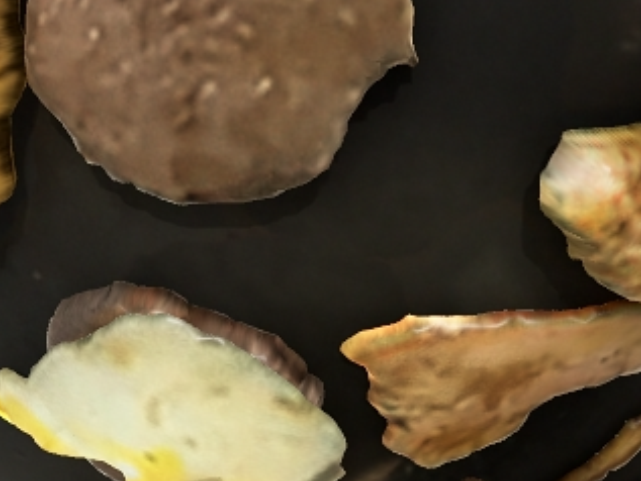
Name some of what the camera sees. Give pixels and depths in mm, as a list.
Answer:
- brown beef patty (243, 45): 108 mm

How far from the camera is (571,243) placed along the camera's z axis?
128 millimetres

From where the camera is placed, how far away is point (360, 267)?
146 mm

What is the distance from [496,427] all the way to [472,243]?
0.07 m

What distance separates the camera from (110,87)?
0.11 meters

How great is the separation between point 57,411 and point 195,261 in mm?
77

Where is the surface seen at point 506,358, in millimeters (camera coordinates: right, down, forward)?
(55, 36, 148)

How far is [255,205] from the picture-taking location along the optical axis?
0.460ft

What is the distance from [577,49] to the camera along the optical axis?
0.12 m

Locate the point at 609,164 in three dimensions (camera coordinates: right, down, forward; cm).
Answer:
(6.6, -1.5, 10.7)

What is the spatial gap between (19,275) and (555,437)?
19.6 centimetres

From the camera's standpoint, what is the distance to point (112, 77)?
4.44 inches

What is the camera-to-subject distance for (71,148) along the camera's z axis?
0.14 meters

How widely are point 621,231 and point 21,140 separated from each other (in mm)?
165

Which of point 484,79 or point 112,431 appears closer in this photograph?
point 484,79

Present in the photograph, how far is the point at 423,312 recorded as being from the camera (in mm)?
151
